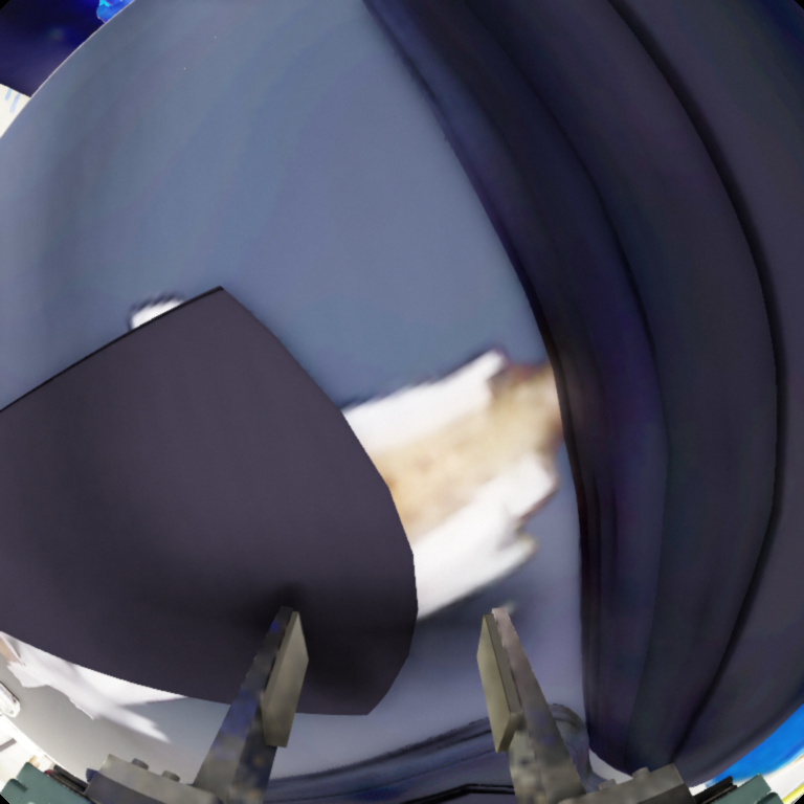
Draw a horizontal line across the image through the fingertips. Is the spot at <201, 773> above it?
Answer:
No
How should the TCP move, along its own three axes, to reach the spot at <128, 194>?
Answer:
Left: 3.8 in, up: 6.0 in, forward: 0.8 in
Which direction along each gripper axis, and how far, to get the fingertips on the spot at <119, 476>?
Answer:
Left: 4.1 in, up: 1.9 in, forward: 0.7 in
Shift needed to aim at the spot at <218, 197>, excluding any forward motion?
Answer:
Left: 2.2 in, up: 5.6 in
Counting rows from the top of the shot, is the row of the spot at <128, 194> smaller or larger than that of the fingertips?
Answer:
Smaller
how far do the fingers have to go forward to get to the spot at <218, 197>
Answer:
Roughly 0.8 in
